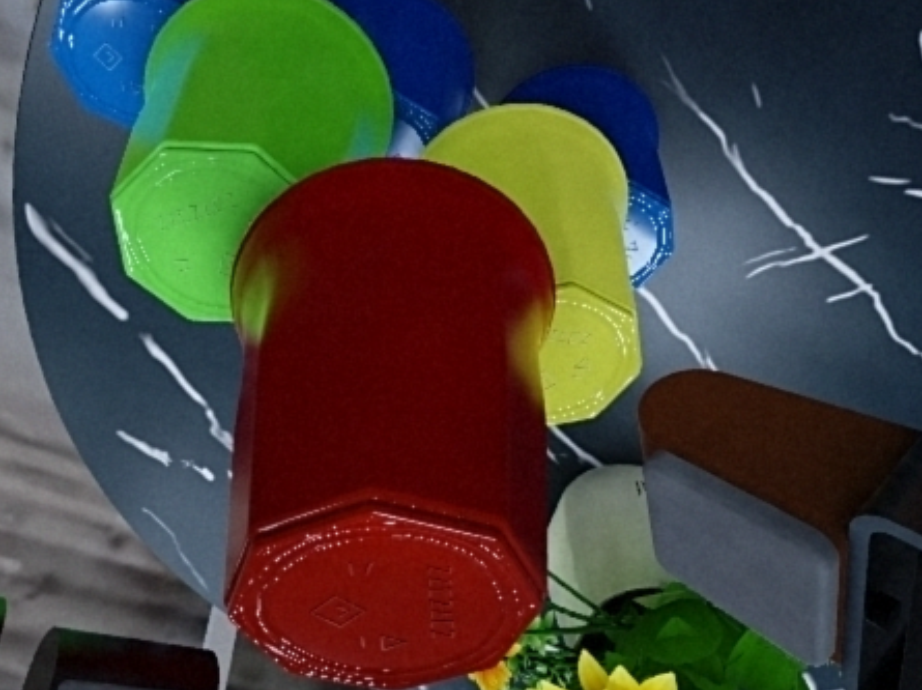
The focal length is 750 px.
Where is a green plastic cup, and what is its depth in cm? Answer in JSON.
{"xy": [185, 199], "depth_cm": 16.0}
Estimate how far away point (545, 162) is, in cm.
21.1
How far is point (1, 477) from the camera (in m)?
1.51
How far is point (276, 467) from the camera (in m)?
0.11
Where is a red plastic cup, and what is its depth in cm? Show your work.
Location: (400, 284)
Edges: (385, 689), (396, 157)
Size in pixels = √((396 - 385)² + (689 - 157)²) = 532 px
Physical size ≈ 9.6 cm
Depth = focal length · physical size / size in pixels = 750 · 9.6 / 532 = 13.5 cm
